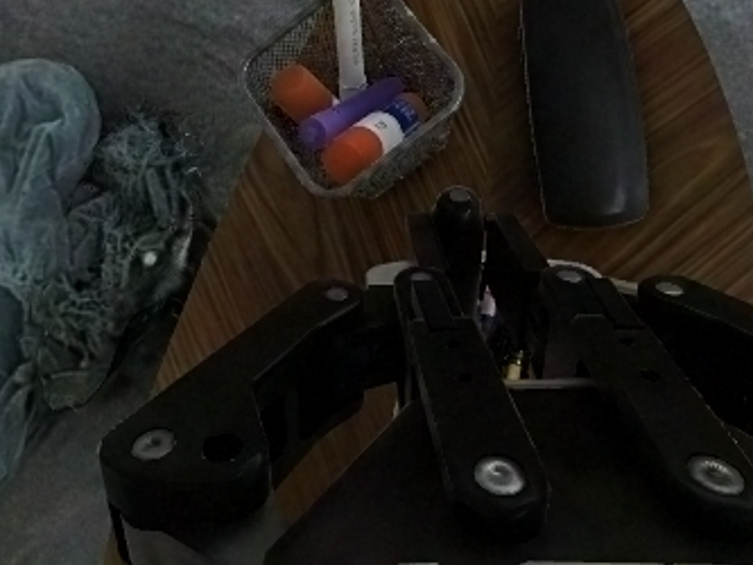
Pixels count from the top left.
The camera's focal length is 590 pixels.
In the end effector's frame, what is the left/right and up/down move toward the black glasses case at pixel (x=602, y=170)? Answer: 11.5 cm right, 3.1 cm down
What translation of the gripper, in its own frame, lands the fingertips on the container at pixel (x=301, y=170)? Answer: 5.7 cm left, 2.1 cm down, 13.8 cm forward
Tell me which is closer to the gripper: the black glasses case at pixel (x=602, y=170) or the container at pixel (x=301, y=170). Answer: the container
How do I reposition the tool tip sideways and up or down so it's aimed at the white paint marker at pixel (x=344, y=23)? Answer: 3.4 cm left, 5.0 cm up
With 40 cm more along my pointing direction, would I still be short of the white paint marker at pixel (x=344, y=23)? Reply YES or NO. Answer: NO
